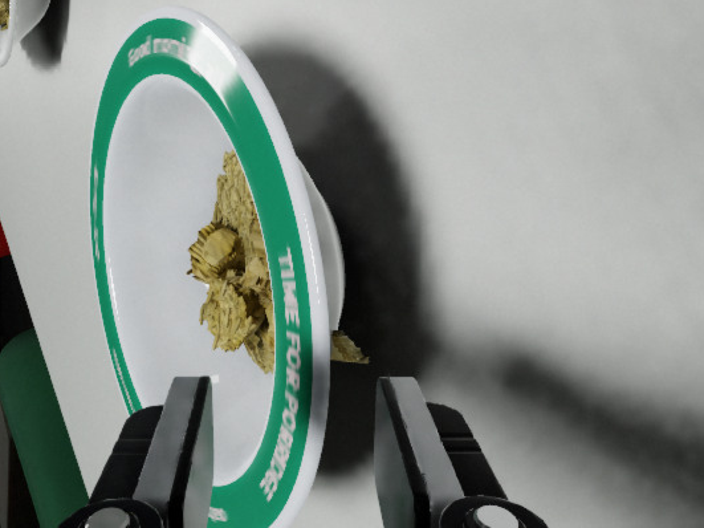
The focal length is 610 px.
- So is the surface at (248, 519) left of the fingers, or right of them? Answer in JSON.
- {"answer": "left"}
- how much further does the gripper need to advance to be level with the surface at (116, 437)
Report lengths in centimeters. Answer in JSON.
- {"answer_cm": 30}
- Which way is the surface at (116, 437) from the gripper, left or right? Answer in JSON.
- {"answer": "left"}
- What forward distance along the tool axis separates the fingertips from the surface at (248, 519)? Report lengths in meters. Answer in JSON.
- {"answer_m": 0.04}
